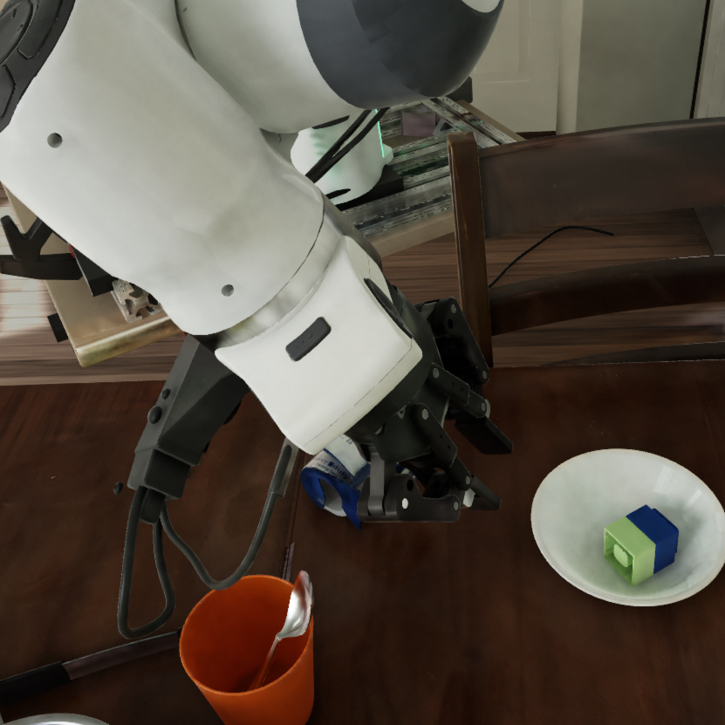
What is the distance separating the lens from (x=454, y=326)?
49.5 centimetres

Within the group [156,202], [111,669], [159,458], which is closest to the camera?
[156,202]

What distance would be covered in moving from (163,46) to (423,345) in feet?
0.607

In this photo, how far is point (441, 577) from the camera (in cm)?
63.5

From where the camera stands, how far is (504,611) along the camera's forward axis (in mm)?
608

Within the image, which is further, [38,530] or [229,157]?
[38,530]

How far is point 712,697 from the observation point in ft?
1.787

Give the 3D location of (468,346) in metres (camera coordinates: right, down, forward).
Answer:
(0.062, -0.009, 0.505)

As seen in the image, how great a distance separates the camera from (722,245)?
220.9cm

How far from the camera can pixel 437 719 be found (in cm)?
55.7

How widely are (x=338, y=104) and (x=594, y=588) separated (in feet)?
1.241

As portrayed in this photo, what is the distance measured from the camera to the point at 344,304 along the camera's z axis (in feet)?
1.172

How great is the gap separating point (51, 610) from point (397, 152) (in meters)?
0.636

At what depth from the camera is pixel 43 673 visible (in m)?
0.593

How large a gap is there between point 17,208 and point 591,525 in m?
0.794

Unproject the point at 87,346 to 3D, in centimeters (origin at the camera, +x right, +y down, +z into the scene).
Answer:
(-26.5, -1.6, 86.5)

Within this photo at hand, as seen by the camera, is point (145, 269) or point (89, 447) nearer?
point (145, 269)

